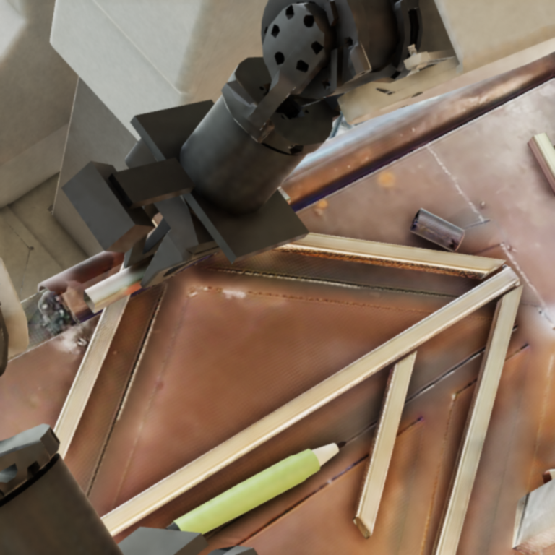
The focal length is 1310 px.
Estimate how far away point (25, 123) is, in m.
1.29
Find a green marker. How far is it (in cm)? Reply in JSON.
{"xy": [222, 510], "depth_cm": 78.1}
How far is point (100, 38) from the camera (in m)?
1.05
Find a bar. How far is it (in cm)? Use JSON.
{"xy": [131, 280], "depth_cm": 80.4}
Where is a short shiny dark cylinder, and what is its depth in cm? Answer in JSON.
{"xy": [421, 227], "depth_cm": 89.9}
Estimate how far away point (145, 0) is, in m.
0.94
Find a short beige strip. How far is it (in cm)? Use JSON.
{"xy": [385, 420], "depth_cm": 83.5}
